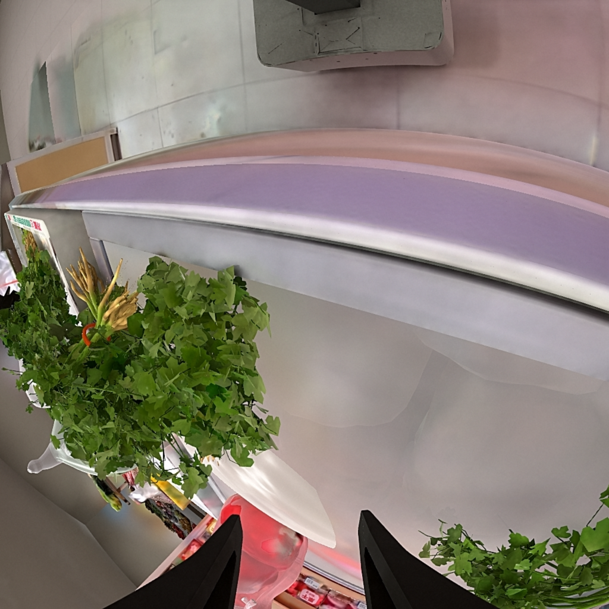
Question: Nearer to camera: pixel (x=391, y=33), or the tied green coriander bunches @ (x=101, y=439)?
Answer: the tied green coriander bunches @ (x=101, y=439)

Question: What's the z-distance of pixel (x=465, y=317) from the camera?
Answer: 11.3 centimeters

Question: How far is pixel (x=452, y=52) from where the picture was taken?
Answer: 55.8 centimeters

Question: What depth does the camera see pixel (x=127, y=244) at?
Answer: 23.3 centimeters

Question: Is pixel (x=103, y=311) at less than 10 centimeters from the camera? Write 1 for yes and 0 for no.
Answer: 0

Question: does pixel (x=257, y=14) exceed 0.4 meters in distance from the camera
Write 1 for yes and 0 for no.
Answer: 1

